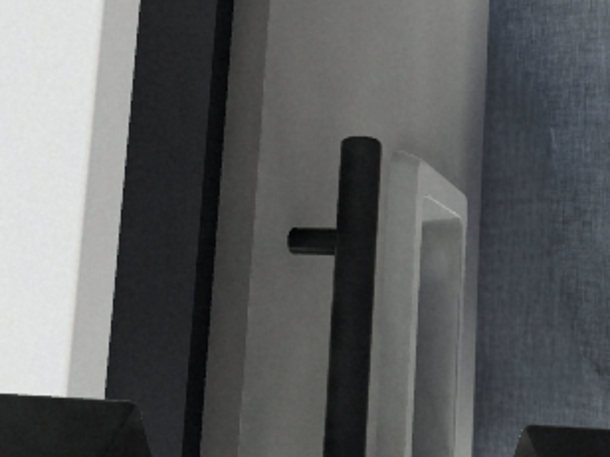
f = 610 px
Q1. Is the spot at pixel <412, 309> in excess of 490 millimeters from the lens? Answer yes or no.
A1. no

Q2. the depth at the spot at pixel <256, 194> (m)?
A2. approx. 0.163 meters

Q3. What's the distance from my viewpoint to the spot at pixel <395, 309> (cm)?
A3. approx. 25.5 centimeters

